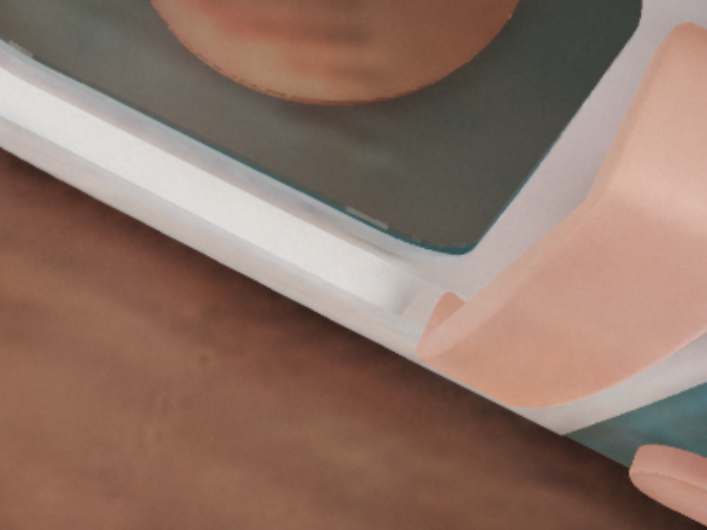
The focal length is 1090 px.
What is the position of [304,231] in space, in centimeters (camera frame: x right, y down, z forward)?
(-0.9, -0.6, 19.5)

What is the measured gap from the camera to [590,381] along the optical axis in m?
0.139

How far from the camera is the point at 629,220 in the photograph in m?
0.105

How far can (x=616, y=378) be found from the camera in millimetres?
134

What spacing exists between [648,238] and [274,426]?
4.82 inches

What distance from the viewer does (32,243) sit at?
220 millimetres

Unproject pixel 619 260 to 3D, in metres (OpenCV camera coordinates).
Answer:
(0.025, 0.000, 0.110)

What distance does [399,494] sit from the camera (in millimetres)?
215

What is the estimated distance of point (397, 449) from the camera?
0.218 m

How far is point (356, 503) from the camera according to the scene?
21.3 centimetres

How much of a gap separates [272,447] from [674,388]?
0.078 meters

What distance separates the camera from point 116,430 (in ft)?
0.691

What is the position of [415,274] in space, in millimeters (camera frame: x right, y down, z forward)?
(10, 2, 193)

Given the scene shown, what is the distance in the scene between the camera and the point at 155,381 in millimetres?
215
